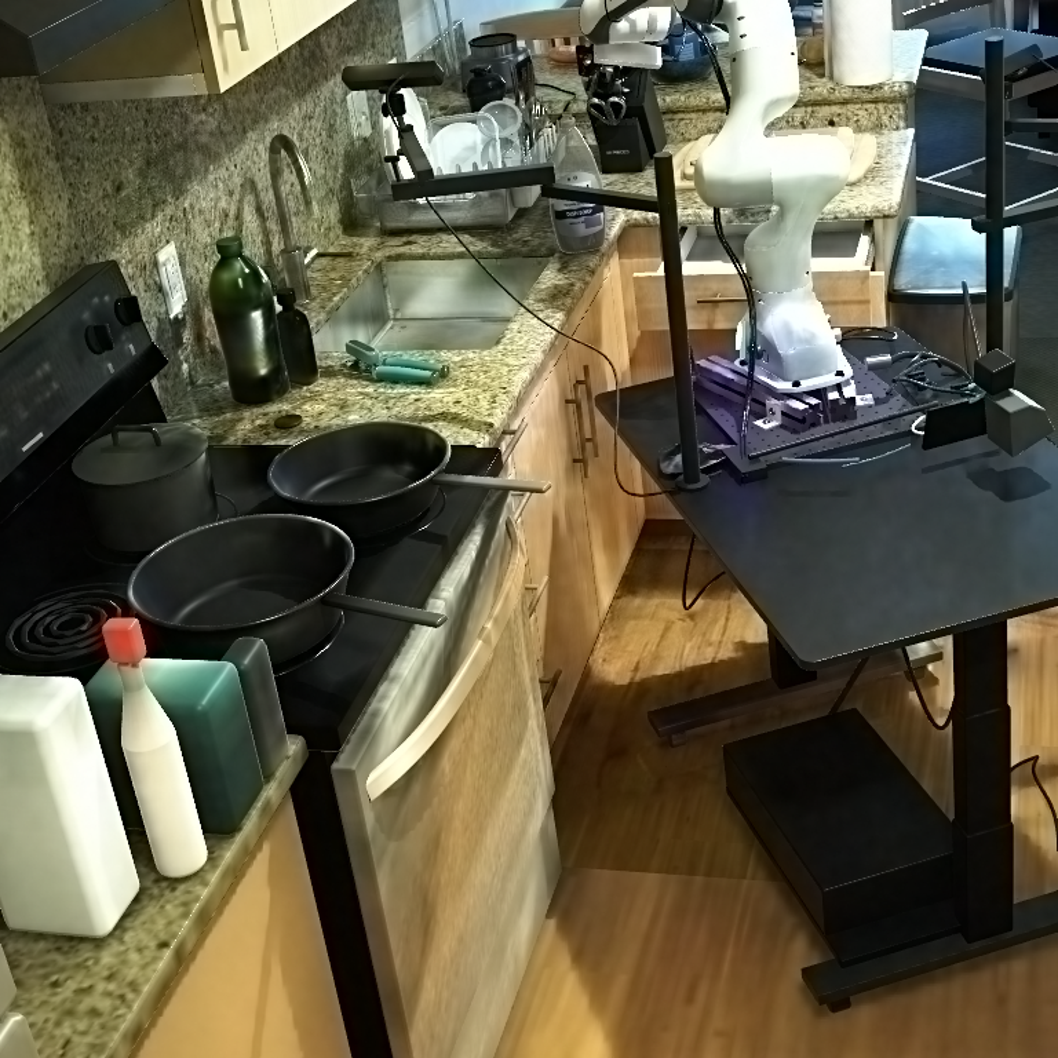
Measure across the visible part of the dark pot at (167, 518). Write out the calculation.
Real size ~ 18.2 cm
Edges: (92, 520), (214, 491)
Size in pixels = sqrt((214 - 92)**2 + (520 - 491)**2) = 125 px
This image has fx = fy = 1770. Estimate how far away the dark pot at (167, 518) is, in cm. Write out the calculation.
Distance = focal length * real size / size in pixels = 1770 * 18.2 / 125 = 257.7 cm
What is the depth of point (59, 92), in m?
2.681
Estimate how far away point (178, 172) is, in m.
3.112
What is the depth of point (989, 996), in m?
2.784
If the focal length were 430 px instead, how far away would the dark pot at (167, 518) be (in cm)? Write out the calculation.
Distance = focal length * real size / size in pixels = 430 * 18.2 / 125 = 62.6 cm
